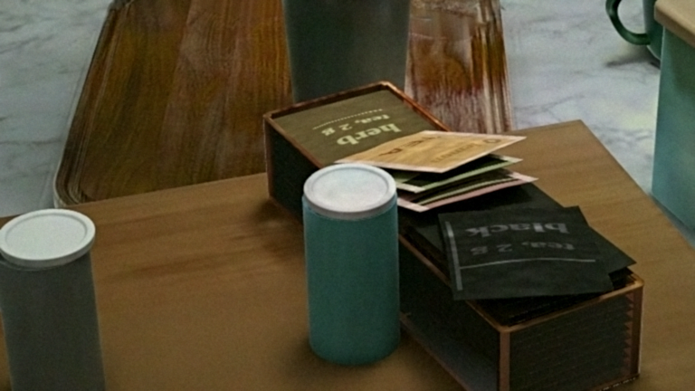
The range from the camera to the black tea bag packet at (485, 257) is 86.9 cm.
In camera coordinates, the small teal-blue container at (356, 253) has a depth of 88.6 cm.
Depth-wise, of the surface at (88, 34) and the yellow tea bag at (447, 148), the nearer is the yellow tea bag at (447, 148).
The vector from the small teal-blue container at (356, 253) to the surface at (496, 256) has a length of 6.6 cm.
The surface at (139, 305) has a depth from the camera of 96.9 cm.
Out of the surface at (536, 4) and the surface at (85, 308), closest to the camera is the surface at (85, 308).
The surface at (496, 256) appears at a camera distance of 86.8 cm.
